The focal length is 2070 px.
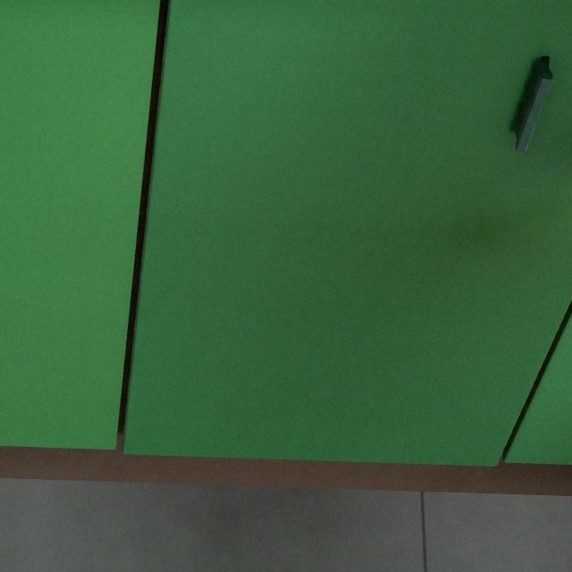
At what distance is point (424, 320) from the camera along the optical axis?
61.12 inches

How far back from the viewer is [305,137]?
4.417 ft

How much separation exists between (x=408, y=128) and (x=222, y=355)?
0.322 m

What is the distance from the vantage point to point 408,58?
1.277m

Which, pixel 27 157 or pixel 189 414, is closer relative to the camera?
pixel 27 157

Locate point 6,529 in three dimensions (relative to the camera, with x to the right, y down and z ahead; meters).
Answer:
(-0.242, 0.211, 1.795)

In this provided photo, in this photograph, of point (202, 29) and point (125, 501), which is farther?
point (125, 501)

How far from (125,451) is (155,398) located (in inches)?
3.88

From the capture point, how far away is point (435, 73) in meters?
1.291

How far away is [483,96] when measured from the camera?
131.3 centimetres

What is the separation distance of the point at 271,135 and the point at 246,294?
201mm

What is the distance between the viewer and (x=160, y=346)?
1578 mm

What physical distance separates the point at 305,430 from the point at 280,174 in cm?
37.4

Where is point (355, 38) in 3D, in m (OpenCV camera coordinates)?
(0.042, -0.150, 1.259)

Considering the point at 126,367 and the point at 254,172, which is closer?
the point at 254,172

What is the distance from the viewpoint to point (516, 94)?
1.311 m

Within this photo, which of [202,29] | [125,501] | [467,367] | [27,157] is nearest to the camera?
[202,29]

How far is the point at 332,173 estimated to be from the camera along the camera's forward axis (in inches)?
54.46

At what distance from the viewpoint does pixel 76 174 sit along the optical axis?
1385 mm

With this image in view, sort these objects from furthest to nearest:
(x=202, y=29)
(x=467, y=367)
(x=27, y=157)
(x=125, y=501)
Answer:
(x=125, y=501) → (x=467, y=367) → (x=27, y=157) → (x=202, y=29)

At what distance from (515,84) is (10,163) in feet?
1.105

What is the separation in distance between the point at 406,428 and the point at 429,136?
1.360 ft

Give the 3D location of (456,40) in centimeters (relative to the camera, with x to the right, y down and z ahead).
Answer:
(10.4, -14.9, 126.3)
